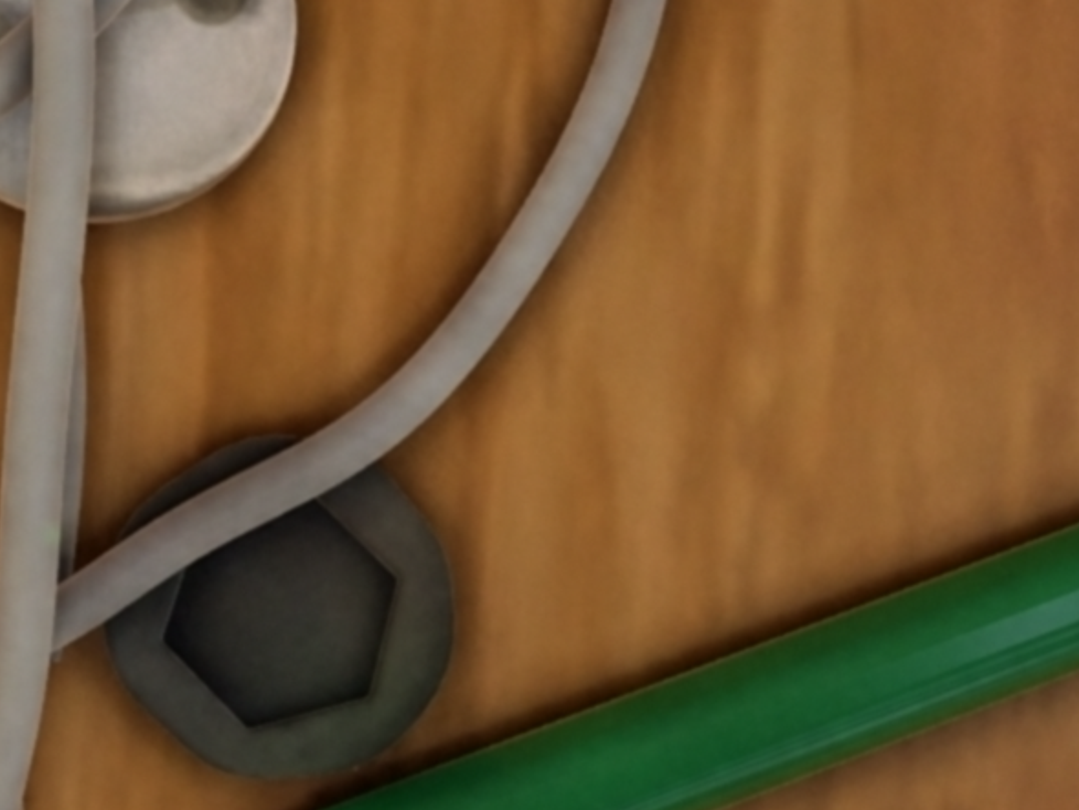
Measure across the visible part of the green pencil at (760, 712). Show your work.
Physical span: about 1.1 cm
Edge pixels: (738, 652), (787, 784)
Apparent span = sqrt((787 - 738)^2 + (784 - 652)^2) = 141 px
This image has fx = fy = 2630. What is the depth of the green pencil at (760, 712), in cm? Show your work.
Depth = focal length * physical span / apparent span = 2630 * 1.1 / 141 = 20.5 cm
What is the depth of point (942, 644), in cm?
20.4
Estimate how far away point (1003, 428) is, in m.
0.217
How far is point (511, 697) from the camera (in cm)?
21.1
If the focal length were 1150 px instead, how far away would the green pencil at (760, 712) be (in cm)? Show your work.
Depth = focal length * physical span / apparent span = 1150 * 1.1 / 141 = 9.0 cm
